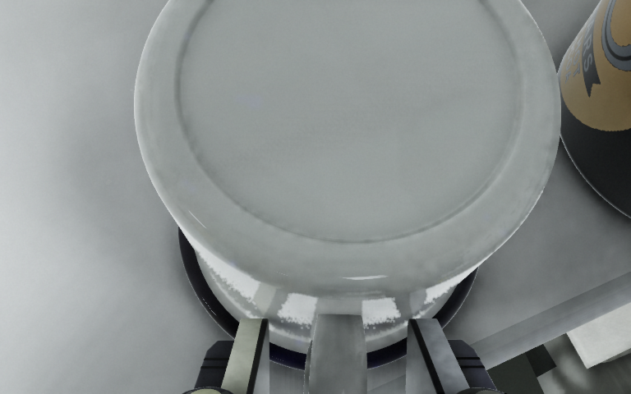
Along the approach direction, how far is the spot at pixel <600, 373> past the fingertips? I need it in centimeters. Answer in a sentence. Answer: The spot at pixel <600, 373> lies ahead of the gripper tips, along the gripper axis, by 19.6 cm.
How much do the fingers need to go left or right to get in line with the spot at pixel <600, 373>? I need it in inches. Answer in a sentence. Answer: Lining my fingers up with the spot at pixel <600, 373> takes a sideways move of 6.5 in right.
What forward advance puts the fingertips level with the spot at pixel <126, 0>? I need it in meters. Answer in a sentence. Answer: Along the tool axis, the spot at pixel <126, 0> sits beyond the tool tip by 0.089 m.
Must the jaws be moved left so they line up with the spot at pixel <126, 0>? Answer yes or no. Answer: yes
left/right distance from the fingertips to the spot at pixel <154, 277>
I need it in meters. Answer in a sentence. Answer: The left/right displacement of the spot at pixel <154, 277> relative to the tool tip is 0.053 m left.
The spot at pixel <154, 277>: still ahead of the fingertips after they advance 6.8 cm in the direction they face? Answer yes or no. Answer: no
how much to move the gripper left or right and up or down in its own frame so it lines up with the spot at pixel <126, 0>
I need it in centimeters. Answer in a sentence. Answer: The sideways and vertical offset from the gripper's axis to the spot at pixel <126, 0> is 7.2 cm left and 9.1 cm up.
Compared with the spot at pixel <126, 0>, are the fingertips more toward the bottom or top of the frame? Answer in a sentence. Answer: The fingertips are closer to the bottom edge than the spot at pixel <126, 0>.
